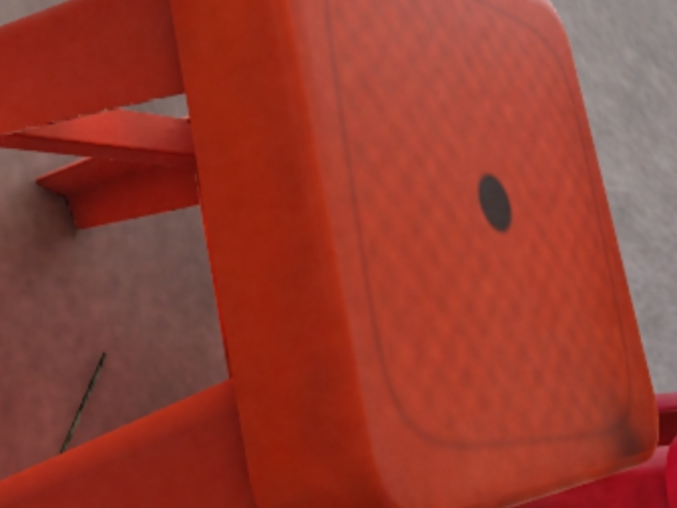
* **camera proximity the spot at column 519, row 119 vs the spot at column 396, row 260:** spot at column 396, row 260
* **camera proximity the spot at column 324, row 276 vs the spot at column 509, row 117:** spot at column 324, row 276
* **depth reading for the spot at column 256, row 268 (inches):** 16.4
